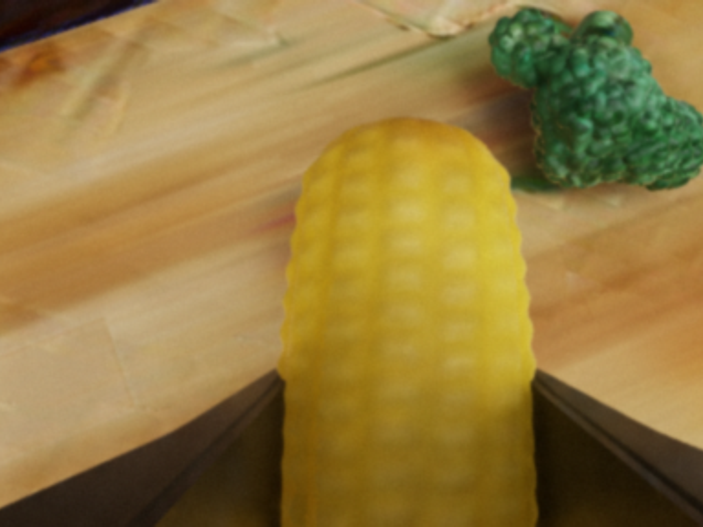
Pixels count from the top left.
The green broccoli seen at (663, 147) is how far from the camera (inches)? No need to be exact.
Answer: 6 inches.
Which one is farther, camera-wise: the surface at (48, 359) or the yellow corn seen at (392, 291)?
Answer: The surface at (48, 359).
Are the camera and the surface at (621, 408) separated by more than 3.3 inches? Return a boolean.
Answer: True
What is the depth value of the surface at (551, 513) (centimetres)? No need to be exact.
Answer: 8 centimetres.
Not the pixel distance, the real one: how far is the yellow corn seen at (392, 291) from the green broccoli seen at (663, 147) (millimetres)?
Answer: 107 millimetres.
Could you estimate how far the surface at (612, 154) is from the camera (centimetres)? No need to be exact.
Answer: 16 centimetres.
